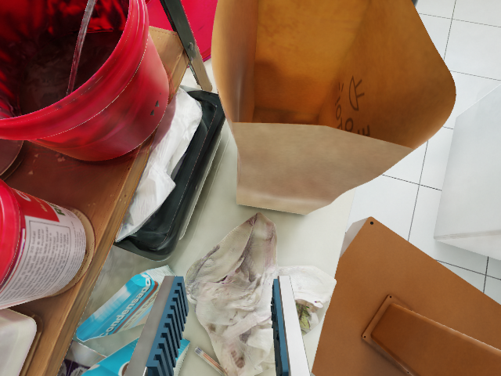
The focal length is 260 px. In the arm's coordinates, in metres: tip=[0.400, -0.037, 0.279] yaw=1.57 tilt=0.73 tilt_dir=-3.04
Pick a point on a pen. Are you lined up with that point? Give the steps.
Pen: at (214, 363)
Going straight down, the gripper lands at: (258, 265)
Error right in the picture: about -0.069 m
Error up in the picture: about -0.138 m
Picture right, in the arm's axes = (cos(yaw), sin(yaw)) = (cos(1.57), sin(1.57)) = (0.001, 1.000)
Picture up, in the arm's axes = (-sin(yaw), cos(yaw)) = (-1.000, 0.001)
Move = error right * picture right + error up * picture up = -0.069 * (0.001, 1.000) + (-0.138) * (-1.000, 0.001) = (0.138, -0.069) m
Target = tip + move = (0.400, -0.037) + (0.138, -0.069) = (0.538, -0.106) m
Distance to move = sqrt(0.138^2 + (-0.069)^2) = 0.154 m
Lined up (within 0.02 m)? 0.154 >= 0.02, so no
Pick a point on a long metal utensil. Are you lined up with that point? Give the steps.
Long metal utensil: at (81, 36)
Going straight down, the gripper lands at: (258, 265)
Error right in the picture: about -0.165 m
Error up in the picture: about 0.230 m
Picture right, in the arm's axes = (cos(yaw), sin(yaw)) = (cos(1.57), sin(1.57)) = (0.001, 1.000)
Picture up, in the arm's axes = (-sin(yaw), cos(yaw)) = (-1.000, 0.001)
Move = error right * picture right + error up * picture up = -0.165 * (0.001, 1.000) + 0.230 * (-1.000, 0.001) = (-0.230, -0.165) m
Target = tip + move = (0.400, -0.037) + (-0.230, -0.165) = (0.170, -0.202) m
Distance to move = sqrt((-0.230)^2 + (-0.165)^2) = 0.283 m
Lined up (within 0.02 m)? 0.283 >= 0.02, so no
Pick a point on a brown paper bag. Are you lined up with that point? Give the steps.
Brown paper bag: at (299, 115)
Going straight down, the gripper lands at: (258, 265)
Error right in the picture: about 0.071 m
Error up in the picture: about 0.254 m
Picture right, in the arm's axes = (cos(yaw), sin(yaw)) = (cos(1.57), sin(1.57)) = (0.001, 1.000)
Picture up, in the arm's axes = (-sin(yaw), cos(yaw)) = (-1.000, 0.001)
Move = error right * picture right + error up * picture up = 0.071 * (0.001, 1.000) + 0.254 * (-1.000, 0.001) = (-0.254, 0.071) m
Target = tip + move = (0.400, -0.037) + (-0.254, 0.071) = (0.146, 0.034) m
Distance to move = sqrt((-0.254)^2 + 0.071^2) = 0.264 m
Lined up (within 0.02 m)? 0.264 >= 0.02, so no
